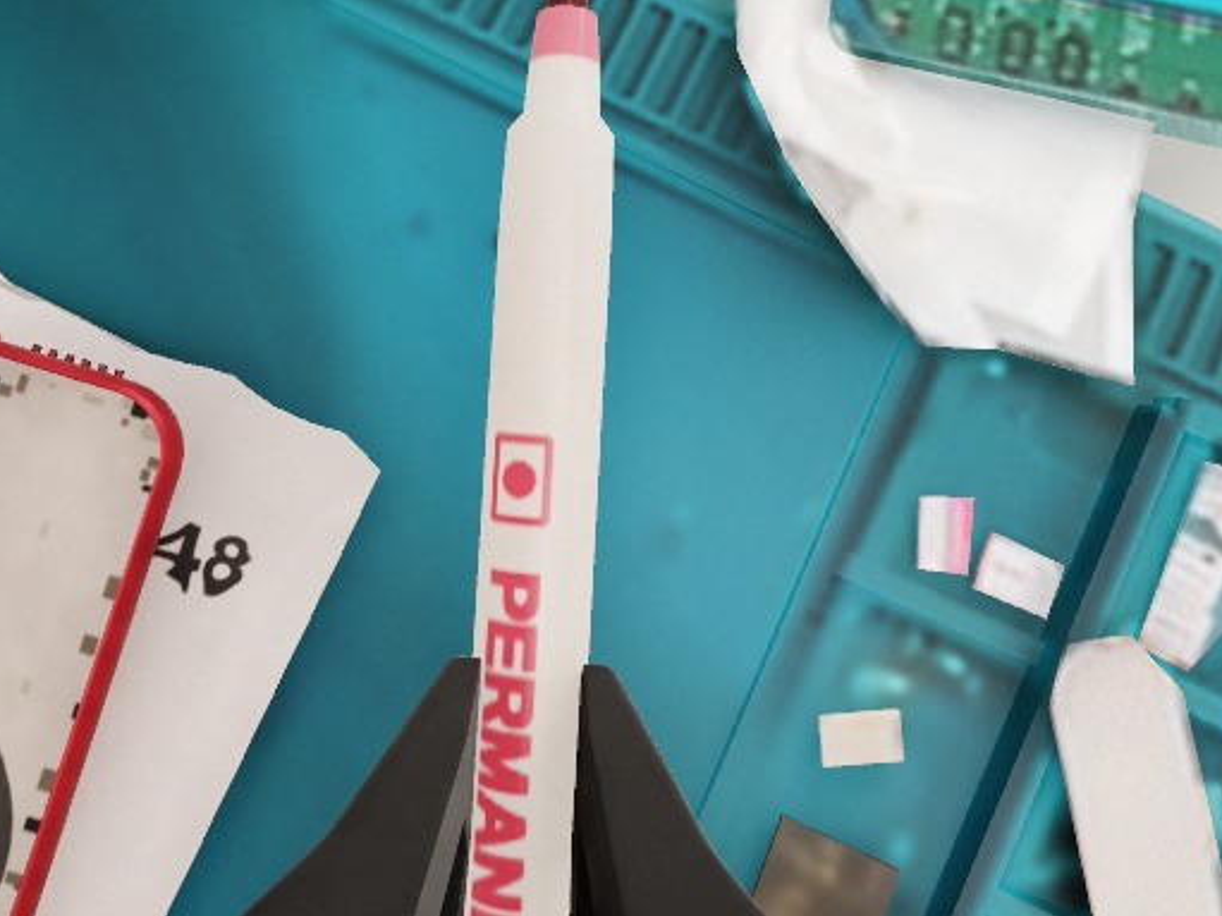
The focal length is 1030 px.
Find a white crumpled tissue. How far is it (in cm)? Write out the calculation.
Position in the image: (974, 223)
Edge pixels: (736, 9), (1133, 304)
Apparent size = √((1133 - 736)² + (304 - 9)²) = 495 px
True size ≈ 7.6 cm
Distance from the camera = focal length × true size / apparent size = 1030 × 7.6 / 495 = 15.8 cm
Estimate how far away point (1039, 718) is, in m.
0.153
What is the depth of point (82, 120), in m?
0.167
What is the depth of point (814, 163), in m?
0.162
